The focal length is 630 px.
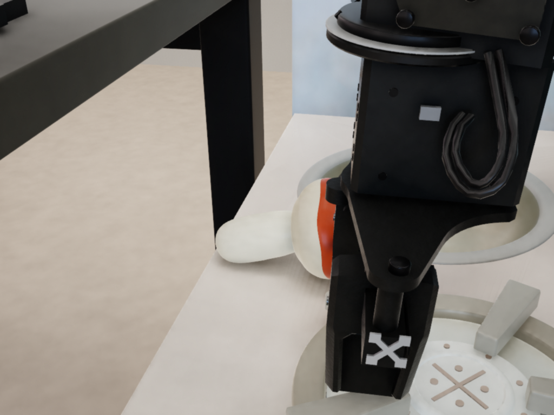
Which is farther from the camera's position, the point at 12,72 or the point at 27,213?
the point at 27,213

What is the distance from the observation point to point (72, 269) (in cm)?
139.6

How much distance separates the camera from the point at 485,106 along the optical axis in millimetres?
161

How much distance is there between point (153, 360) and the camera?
275 millimetres

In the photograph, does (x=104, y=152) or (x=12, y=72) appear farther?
(x=104, y=152)

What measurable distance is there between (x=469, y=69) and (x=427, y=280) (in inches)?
2.18

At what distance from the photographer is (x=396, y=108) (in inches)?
6.45

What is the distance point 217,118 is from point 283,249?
35.4cm

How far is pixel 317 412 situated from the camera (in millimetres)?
225

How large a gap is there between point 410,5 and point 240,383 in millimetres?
174

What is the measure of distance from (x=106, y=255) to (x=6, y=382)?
0.40 meters

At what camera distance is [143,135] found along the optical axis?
6.773 ft

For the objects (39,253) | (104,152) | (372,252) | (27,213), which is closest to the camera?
(372,252)

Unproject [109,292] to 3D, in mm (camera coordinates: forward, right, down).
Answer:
(1320, -349, 177)

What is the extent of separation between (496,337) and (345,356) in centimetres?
9.3

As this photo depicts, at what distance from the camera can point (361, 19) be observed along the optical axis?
0.16 metres

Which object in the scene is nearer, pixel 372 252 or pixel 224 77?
pixel 372 252

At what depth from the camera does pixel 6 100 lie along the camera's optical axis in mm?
233

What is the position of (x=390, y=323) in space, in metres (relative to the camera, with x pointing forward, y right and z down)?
(0.156, 0.028, 0.029)

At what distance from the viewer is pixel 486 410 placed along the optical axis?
0.773ft

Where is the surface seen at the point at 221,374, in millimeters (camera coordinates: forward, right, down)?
(267, -23, 70)

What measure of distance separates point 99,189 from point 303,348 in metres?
1.53

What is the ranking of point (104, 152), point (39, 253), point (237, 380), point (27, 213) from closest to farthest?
point (237, 380), point (39, 253), point (27, 213), point (104, 152)
